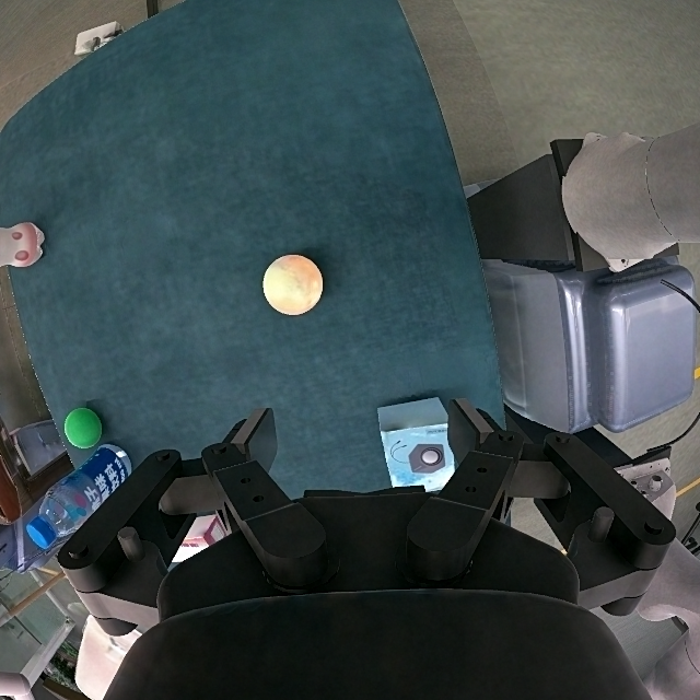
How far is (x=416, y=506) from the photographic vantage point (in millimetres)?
77

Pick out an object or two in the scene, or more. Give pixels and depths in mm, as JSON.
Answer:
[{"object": "white pink drink bottle", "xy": [28, 240], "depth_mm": 354}, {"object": "green ball", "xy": [78, 428], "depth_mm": 407}]

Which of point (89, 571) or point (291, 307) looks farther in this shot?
point (291, 307)

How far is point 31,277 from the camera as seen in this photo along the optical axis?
0.41 meters

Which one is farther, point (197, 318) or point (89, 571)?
point (197, 318)

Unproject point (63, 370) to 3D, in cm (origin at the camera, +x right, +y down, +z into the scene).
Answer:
(-45.7, 3.2, 44.5)

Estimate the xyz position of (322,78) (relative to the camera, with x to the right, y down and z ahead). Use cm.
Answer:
(-3.3, -32.6, 34.3)

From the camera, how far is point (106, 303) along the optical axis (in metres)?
0.42

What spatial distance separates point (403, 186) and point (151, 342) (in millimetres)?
374

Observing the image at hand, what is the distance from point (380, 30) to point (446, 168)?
0.694ft

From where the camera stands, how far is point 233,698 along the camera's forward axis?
0.02 m

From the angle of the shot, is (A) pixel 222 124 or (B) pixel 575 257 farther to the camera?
(B) pixel 575 257

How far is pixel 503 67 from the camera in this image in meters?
0.92

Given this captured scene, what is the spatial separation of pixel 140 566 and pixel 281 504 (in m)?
0.04

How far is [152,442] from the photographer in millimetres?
466

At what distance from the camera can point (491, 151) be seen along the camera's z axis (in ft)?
3.32

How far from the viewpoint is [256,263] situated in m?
0.40

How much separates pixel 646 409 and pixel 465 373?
0.31 meters
